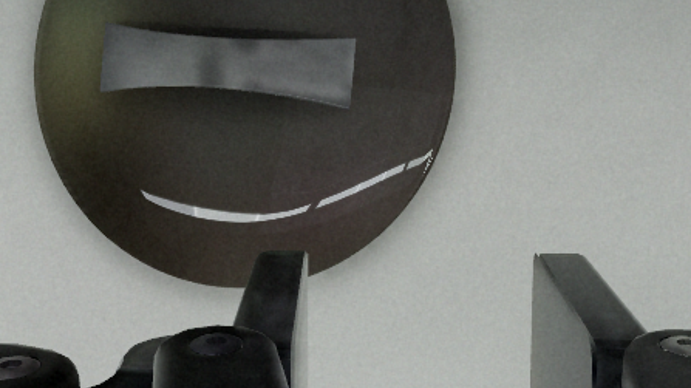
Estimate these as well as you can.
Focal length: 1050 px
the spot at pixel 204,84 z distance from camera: 0.26 m.
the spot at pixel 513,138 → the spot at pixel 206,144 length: 0.08 m.
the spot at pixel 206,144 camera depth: 0.27 m.
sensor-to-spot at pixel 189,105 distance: 0.27 m.
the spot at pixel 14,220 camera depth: 0.29 m.
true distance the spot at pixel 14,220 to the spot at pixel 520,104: 0.14 m.
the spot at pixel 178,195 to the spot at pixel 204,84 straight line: 0.03 m.
